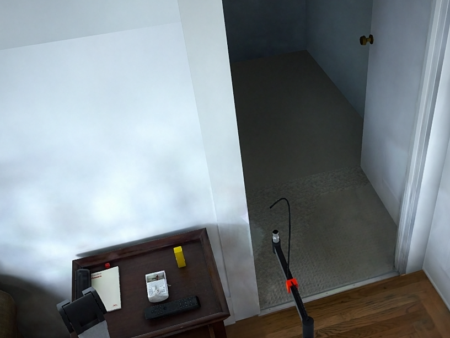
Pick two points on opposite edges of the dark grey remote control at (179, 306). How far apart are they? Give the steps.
Actual size ≈ 18.2 cm
Endpoints: (145, 315), (199, 301)
Size in pixels = √((199 − 145)² + (315 − 301)²) = 56 px
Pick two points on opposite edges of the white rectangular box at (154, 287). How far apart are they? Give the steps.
Actual size ≈ 7.1 cm
Endpoints: (147, 289), (168, 284)
Size in pixels = √((168 − 147)² + (289 − 284)²) = 22 px
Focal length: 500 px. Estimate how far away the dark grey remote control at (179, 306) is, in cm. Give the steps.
Distance = focal length × actual size / size in pixels = 500 × 18.2 / 56 = 162.5 cm
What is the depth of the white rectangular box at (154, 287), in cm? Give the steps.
Distance = focal length × actual size / size in pixels = 500 × 7.1 / 22 = 161.4 cm
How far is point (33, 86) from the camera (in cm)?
144.4
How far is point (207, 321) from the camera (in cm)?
161.1
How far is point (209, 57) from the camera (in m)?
1.548
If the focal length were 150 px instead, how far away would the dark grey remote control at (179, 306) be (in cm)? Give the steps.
Distance = focal length × actual size / size in pixels = 150 × 18.2 / 56 = 48.8 cm
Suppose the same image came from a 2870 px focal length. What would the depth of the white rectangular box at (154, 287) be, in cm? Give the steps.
Distance = focal length × actual size / size in pixels = 2870 × 7.1 / 22 = 926.2 cm
